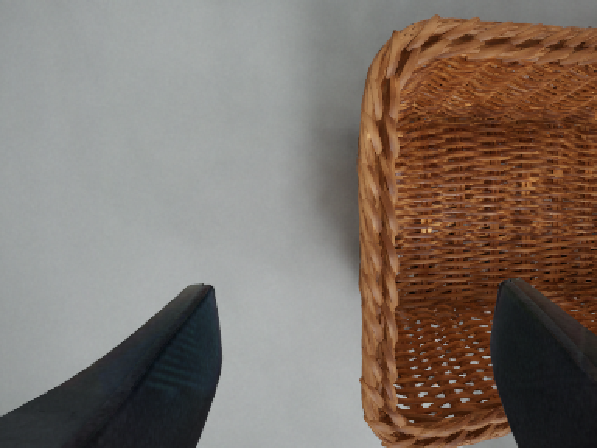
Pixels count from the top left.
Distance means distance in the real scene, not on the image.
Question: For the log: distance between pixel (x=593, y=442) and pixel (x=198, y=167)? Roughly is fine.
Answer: 23 cm

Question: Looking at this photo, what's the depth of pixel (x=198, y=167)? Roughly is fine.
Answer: 28 cm

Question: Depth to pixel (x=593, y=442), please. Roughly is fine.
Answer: 8 cm

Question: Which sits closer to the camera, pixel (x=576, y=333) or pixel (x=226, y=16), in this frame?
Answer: pixel (x=576, y=333)

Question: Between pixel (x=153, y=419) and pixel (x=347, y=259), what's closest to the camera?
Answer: pixel (x=153, y=419)

